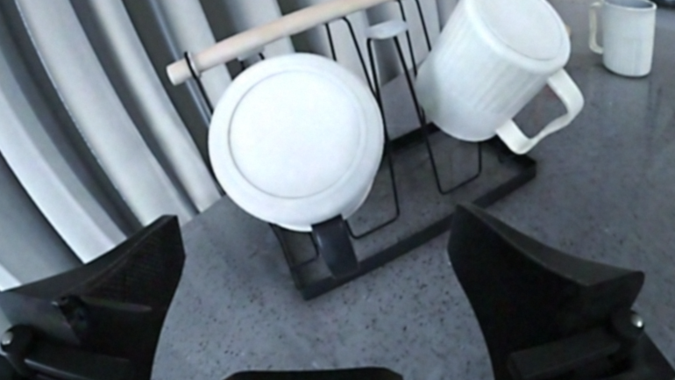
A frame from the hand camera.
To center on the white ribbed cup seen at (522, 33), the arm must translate right.
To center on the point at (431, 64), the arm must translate right.
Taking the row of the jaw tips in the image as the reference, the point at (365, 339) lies below it.
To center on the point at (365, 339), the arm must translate right.
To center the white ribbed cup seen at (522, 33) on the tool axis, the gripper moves 12 cm right and 7 cm up.
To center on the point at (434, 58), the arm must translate right.
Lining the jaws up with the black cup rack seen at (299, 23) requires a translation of 1 cm left and 7 cm up.
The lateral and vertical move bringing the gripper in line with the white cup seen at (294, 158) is 1 cm left and 1 cm up.
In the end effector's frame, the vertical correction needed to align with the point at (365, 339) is 11 cm down.
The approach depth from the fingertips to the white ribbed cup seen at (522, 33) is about 8 cm.
